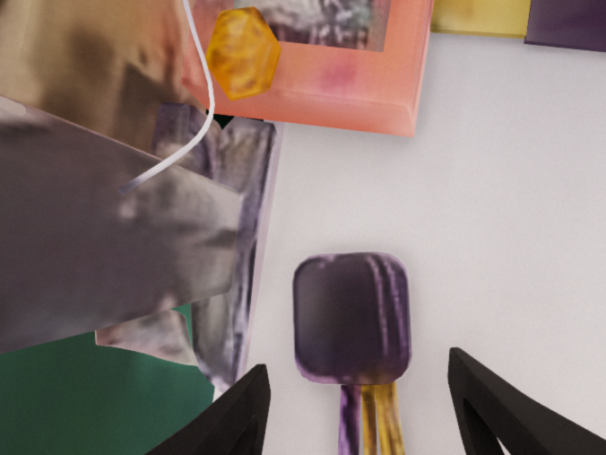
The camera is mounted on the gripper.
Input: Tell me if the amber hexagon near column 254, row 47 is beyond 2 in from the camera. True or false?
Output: true
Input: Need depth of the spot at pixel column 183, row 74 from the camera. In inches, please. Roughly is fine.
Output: 5 in
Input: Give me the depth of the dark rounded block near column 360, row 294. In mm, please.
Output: 114 mm
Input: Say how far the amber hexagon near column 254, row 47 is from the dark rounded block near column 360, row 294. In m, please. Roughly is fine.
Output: 0.09 m
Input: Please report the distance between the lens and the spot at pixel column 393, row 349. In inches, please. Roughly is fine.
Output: 4 in
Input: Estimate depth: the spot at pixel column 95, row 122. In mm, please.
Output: 108 mm
